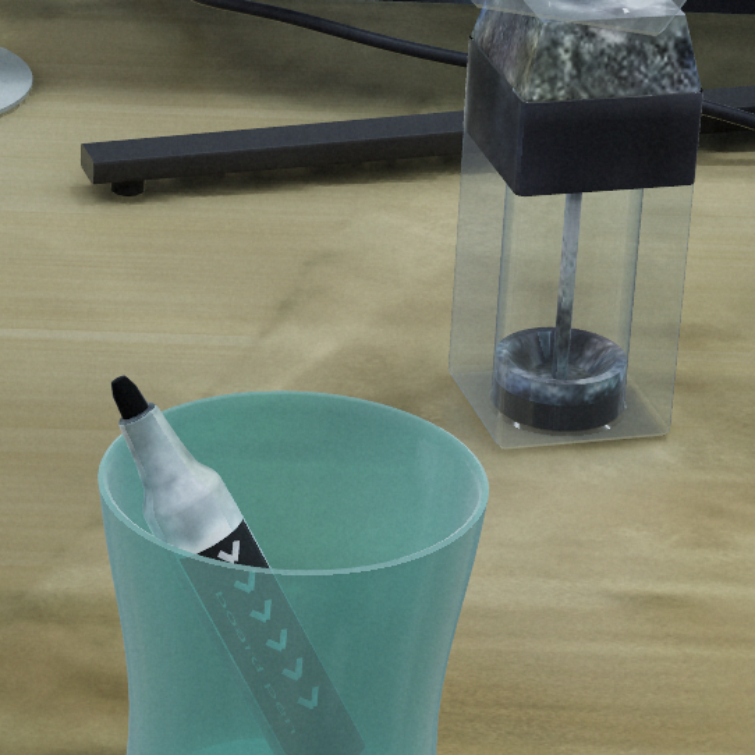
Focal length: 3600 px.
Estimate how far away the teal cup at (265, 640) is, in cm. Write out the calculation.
True size ~ 6.4 cm
Edges: (123, 640), (452, 640)
Size in the image = 452 - 123 = 329 px
Distance = focal length * true size / size in the image = 3600 * 6.4 / 329 = 70.0 cm
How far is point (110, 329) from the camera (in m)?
0.95
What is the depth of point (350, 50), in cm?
113.3
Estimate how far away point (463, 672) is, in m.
0.80
